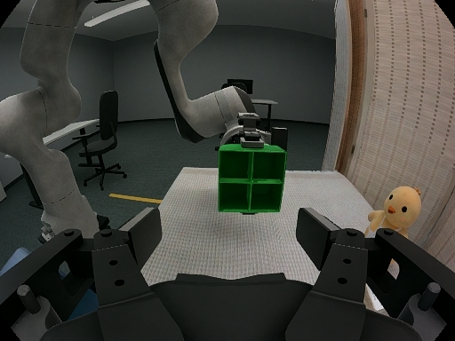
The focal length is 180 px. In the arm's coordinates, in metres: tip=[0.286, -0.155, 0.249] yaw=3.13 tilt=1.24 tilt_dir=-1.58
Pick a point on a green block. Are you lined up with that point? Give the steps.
Green block: pixel (243, 175)
Where the gripper would land, going straight down: (226, 329)
Offset right in the picture ≈ 0.016 m
Offset up in the picture ≈ 0.097 m
Picture right, in the arm's axes = (cos(yaw), sin(yaw)) = (cos(3.13), sin(3.13)) = (-1.000, 0.012)
Picture up, in the arm's axes = (-sin(yaw), cos(yaw)) = (-0.012, -1.000)
Move = offset right × picture right + offset up × picture up = 0.016 × (-1.000, 0.012) + 0.097 × (-0.012, -1.000) = (-0.017, -0.097) m
Goal = tip + move = (0.286, -0.155) + (-0.017, -0.097) = (0.269, -0.252) m
Length of the move = √((-0.017)² + (-0.097)²) = 0.098 m
Lined up (within 0.02 m)? 0.098 ≥ 0.02, so no
